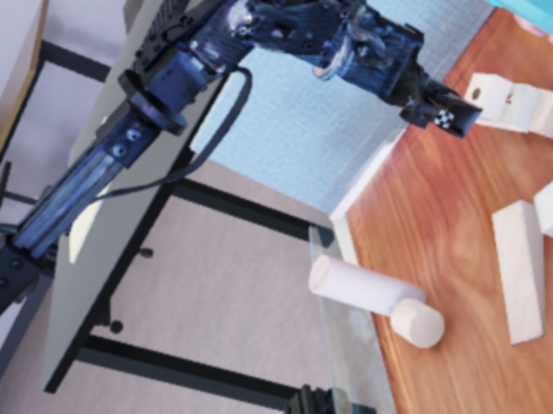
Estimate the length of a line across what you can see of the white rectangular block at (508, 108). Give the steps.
Real size ≈ 3.3 cm
Endpoints: (501, 128), (518, 83)
Size in the image = sqrt((518 - 501)^2 + (128 - 83)^2) = 48 px
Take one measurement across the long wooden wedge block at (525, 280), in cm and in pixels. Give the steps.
Real size ≈ 9.2 cm
Endpoints: (514, 203), (534, 338)
Size in the image = sqrt((534 - 514)^2 + (338 - 203)^2) = 136 px
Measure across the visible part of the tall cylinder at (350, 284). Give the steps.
Real size ≈ 7.2 cm
Endpoints: (310, 271), (400, 300)
Size in the image = sqrt((400 - 310)^2 + (300 - 271)^2) = 95 px
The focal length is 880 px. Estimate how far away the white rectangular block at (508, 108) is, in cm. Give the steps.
Depth = focal length * real size / size in the image = 880 * 3.3 / 48 = 60.5 cm
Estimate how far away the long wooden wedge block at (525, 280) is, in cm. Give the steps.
Depth = focal length * real size / size in the image = 880 * 9.2 / 136 = 59.5 cm
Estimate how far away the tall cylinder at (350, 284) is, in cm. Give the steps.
Depth = focal length * real size / size in the image = 880 * 7.2 / 95 = 66.7 cm
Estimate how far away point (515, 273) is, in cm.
58.6
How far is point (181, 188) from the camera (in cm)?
221.7
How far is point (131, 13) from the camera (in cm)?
221.5
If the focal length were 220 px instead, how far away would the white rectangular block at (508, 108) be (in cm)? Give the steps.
Depth = focal length * real size / size in the image = 220 * 3.3 / 48 = 15.1 cm
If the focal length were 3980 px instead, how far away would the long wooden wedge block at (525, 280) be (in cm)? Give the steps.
Depth = focal length * real size / size in the image = 3980 * 9.2 / 136 = 269.2 cm
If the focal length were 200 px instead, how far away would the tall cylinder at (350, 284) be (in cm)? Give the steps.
Depth = focal length * real size / size in the image = 200 * 7.2 / 95 = 15.2 cm
